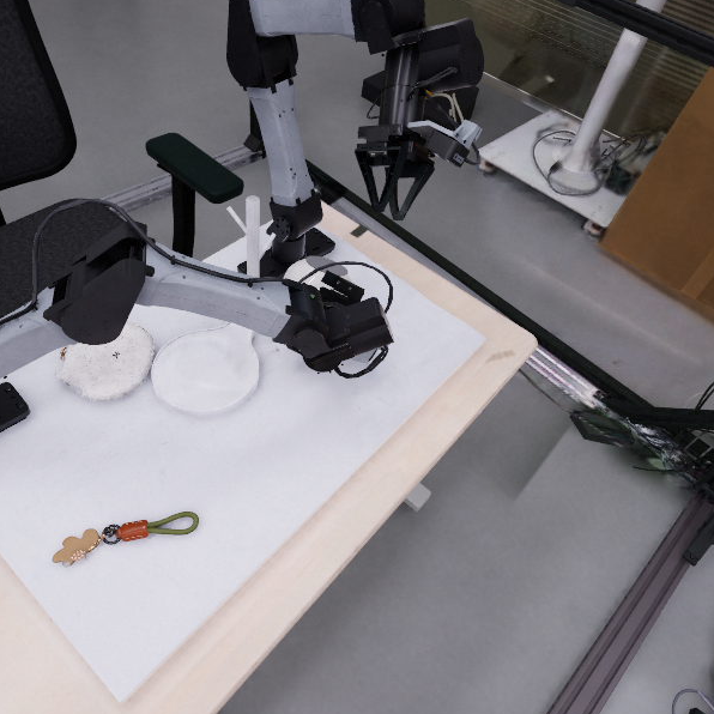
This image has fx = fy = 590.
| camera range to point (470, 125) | 72.6cm |
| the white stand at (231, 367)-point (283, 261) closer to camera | the white stand at (231, 367) |
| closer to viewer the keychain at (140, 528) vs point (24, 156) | the keychain at (140, 528) |
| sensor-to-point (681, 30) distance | 122.0cm |
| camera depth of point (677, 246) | 216.4cm |
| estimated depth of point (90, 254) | 67.4cm |
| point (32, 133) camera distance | 135.1cm |
